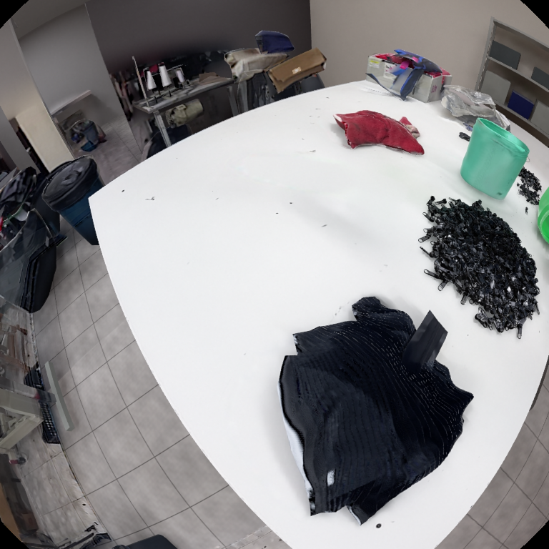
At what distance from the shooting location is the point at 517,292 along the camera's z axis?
0.36 metres

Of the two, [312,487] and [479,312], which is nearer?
[312,487]

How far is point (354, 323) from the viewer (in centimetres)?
35.9

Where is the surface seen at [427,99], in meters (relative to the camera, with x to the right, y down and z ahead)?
(0.766, -0.878, 0.899)

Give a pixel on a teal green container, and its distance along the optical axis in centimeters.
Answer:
[492, 148], 43.1 centimeters

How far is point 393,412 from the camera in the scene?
24.7 cm

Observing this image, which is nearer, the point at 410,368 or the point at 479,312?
the point at 410,368

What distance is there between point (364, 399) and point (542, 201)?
2.781 ft

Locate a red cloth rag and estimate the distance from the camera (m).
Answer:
(373, 129), 0.653 m

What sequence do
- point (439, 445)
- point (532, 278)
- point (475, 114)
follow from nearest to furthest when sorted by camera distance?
point (439, 445) → point (532, 278) → point (475, 114)

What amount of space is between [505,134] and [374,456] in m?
0.86

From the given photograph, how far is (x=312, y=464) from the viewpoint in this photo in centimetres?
25.1

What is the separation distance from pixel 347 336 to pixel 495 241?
0.43 meters

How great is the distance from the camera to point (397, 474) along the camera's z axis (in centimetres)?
22.2

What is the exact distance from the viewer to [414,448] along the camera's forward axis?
0.23 m

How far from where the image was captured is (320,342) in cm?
32.7

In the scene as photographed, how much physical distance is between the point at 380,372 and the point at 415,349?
0.07 meters

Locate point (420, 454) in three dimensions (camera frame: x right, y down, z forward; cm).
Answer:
(18.0, 22.1, 22.1)

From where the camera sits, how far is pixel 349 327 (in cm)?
34.9
